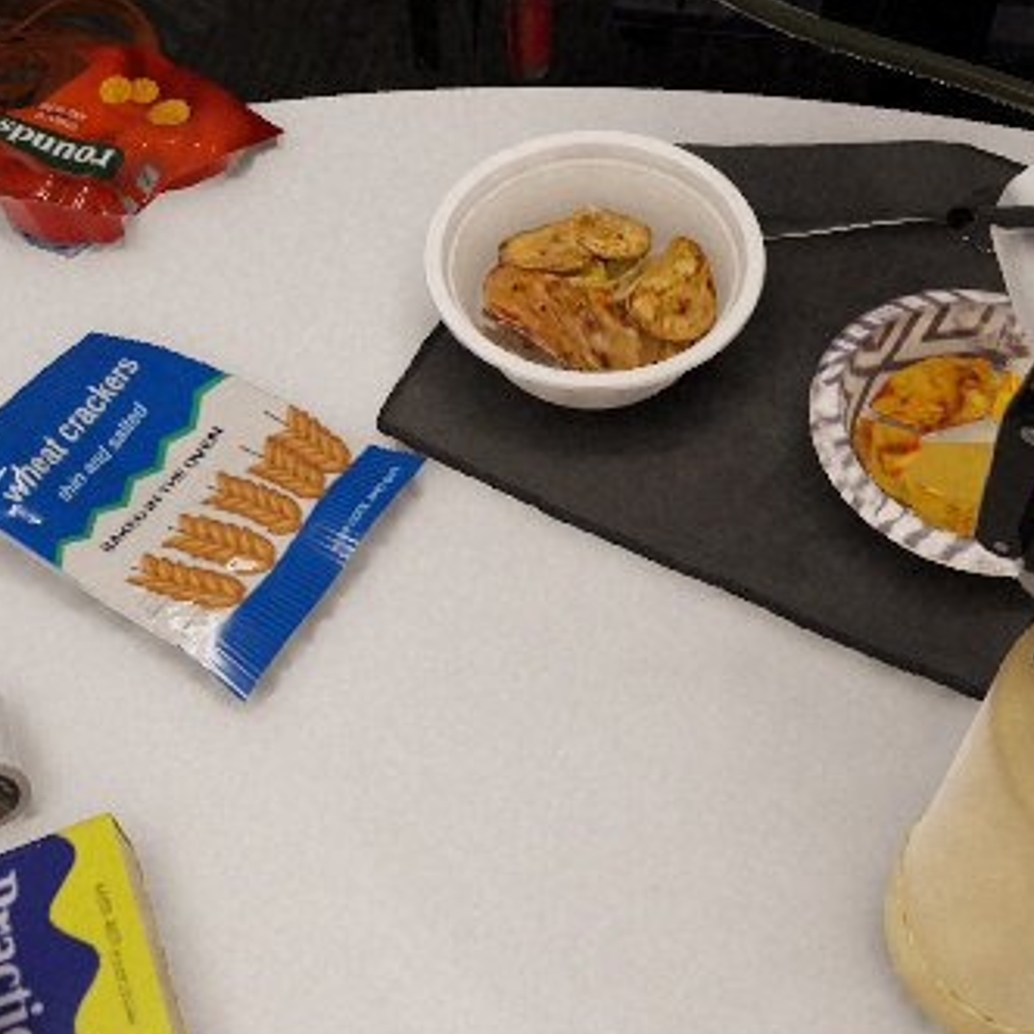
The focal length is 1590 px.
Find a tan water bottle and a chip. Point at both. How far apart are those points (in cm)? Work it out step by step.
Tan water bottle: pixel (976, 914), depth ≈ 49.7 cm
Chip: pixel (951, 393), depth ≈ 73.3 cm
Offset across the image ≈ 17.9 cm
Depth offset = 73.3 - 49.7 = 23.6 cm
Straight-line distance = √(offset across the image² + depth offset²) = √(17.9² + 23.6²) = 29.6 cm
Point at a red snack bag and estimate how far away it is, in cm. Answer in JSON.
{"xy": [82, 194], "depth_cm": 79.2}
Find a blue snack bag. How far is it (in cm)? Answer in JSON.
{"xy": [110, 434], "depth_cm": 72.2}
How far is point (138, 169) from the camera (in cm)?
82.8
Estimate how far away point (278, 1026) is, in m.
0.596
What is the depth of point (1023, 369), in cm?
73.8
